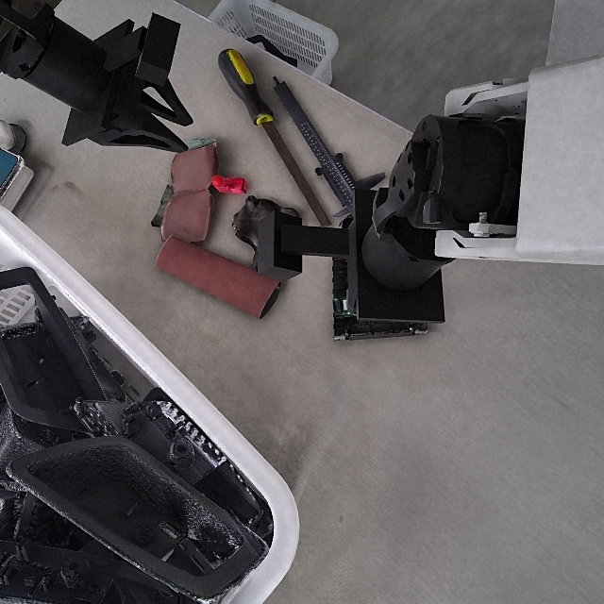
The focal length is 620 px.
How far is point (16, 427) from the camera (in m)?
0.58
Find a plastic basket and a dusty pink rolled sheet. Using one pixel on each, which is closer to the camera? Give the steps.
Plastic basket: pixel (238, 8), depth ≈ 159.2 cm
Dusty pink rolled sheet: pixel (173, 258), depth ≈ 69.5 cm
Depths: 69.5 < 159.2
Closer to the camera: dusty pink rolled sheet
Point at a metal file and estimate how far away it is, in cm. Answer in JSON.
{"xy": [243, 88], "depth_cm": 71.7}
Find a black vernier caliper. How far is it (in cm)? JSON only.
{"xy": [337, 179], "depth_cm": 67.6}
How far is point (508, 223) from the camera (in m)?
0.33
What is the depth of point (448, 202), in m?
0.32
